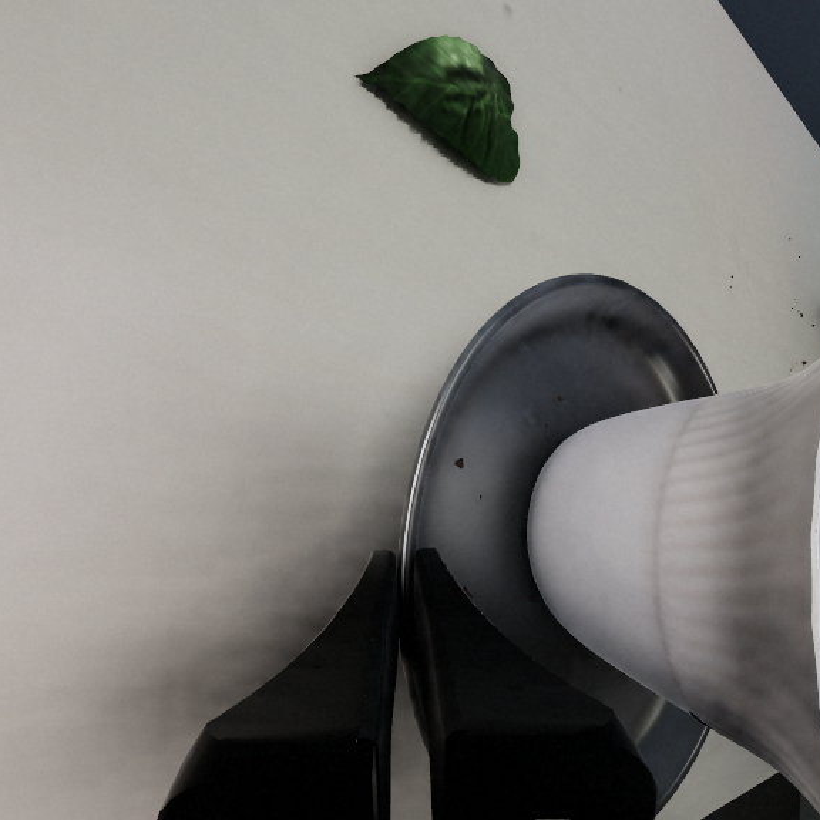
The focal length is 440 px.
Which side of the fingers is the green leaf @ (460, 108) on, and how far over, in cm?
My estimate is 2.7cm to the right.
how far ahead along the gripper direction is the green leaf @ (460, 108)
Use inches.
About 4.8in.
